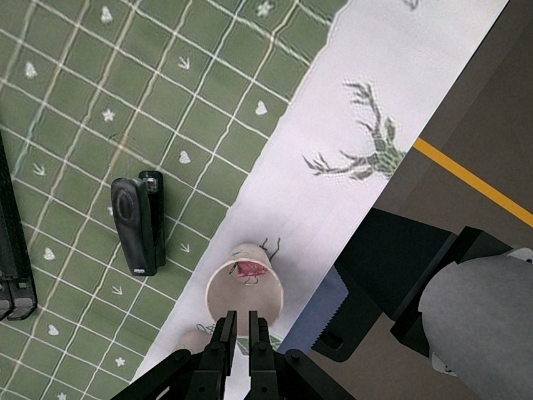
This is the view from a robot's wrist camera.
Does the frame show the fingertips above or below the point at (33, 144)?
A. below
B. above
A. below
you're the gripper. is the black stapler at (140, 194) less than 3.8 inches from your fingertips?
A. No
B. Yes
A. No
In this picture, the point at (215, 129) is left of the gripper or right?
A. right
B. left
B. left
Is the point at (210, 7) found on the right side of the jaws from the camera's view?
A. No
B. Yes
A. No
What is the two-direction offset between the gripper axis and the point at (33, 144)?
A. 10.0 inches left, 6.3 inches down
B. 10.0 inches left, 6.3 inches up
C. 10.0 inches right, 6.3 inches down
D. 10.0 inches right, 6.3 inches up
B. 10.0 inches left, 6.3 inches up
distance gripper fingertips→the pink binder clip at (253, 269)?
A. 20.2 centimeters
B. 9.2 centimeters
B. 9.2 centimeters
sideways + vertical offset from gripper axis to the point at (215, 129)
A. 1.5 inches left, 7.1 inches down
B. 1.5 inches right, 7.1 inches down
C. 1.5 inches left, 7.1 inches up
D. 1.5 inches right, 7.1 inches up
C. 1.5 inches left, 7.1 inches up
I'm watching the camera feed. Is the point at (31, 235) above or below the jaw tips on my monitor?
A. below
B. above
B. above
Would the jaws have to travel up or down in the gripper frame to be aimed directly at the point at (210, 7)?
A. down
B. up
B. up
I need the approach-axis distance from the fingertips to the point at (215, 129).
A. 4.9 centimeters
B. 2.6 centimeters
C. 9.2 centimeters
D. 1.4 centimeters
C. 9.2 centimeters
